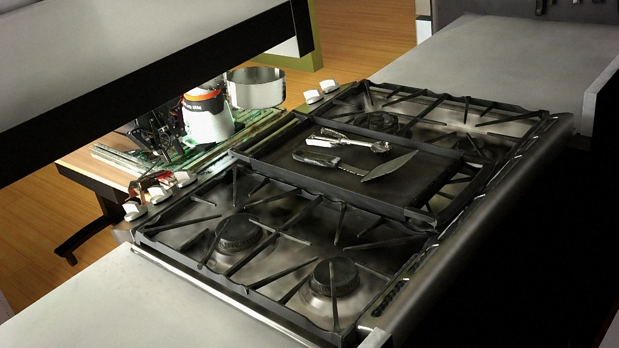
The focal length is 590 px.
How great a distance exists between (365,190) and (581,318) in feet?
3.054

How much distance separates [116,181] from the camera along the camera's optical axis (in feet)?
5.793

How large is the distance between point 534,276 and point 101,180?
1267 millimetres

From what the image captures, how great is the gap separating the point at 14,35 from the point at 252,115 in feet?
4.756

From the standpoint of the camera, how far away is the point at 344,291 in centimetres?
98.4

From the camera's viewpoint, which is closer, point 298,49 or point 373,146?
point 298,49

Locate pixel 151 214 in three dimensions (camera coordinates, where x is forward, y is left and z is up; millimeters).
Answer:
(1200, 324, -82)

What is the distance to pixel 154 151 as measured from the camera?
126.4cm

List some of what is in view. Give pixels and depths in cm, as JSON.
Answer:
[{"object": "round metal container", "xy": [259, 81], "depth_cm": 74.7}, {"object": "metal scoop", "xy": [377, 148], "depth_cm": 120.8}, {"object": "spatula", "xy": [314, 157], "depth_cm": 120.2}, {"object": "range knob", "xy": [183, 182], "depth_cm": 128.3}]

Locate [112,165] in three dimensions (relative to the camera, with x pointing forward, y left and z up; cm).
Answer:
(184.5, 62.0, 2.8)

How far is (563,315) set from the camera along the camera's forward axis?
155.4 cm

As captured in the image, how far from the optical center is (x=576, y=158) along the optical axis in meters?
1.294

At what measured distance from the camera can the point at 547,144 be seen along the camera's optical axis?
112.5cm

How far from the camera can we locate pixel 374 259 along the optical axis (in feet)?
3.530

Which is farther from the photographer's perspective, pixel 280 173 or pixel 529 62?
pixel 529 62

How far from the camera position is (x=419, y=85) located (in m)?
1.605

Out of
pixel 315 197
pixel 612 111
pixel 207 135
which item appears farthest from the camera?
pixel 207 135

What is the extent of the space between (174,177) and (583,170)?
105.8 cm
